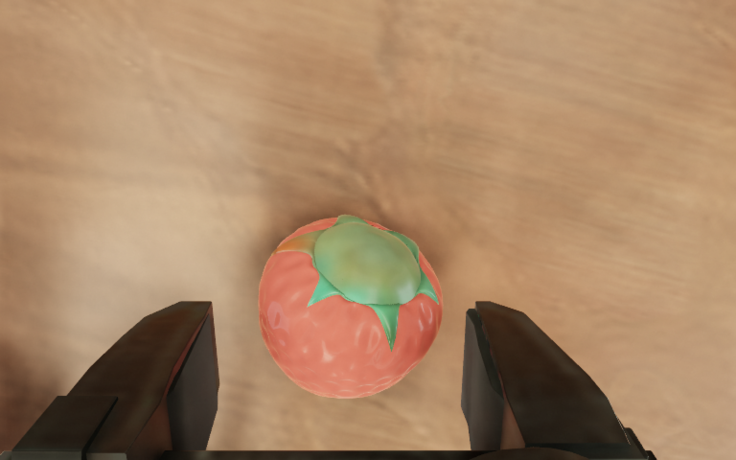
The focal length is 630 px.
[request] If I wanted my jaws lined up with the spot at pixel (108, 145), how far would I slide sideways?
[reply] Left: 5.4 centimeters
[request] Figure out whether the spot at pixel (295, 169) lies left or right of the hand.
[reply] Left
[request] Check the wrist cam and decide if the hand goes up or down to aim at the spot at pixel (295, 169).
[reply] Up
[request] What's the left-right separation from the fingertips to the spot at pixel (563, 11)?
[reply] Right: 4.8 centimeters
[request] Along the tool's pointing axis, how far past the tip is the spot at pixel (563, 11)?
[reply] About 2.6 centimeters
[request] Depth to the spot at pixel (108, 145), please.
[reply] About 14.6 centimeters
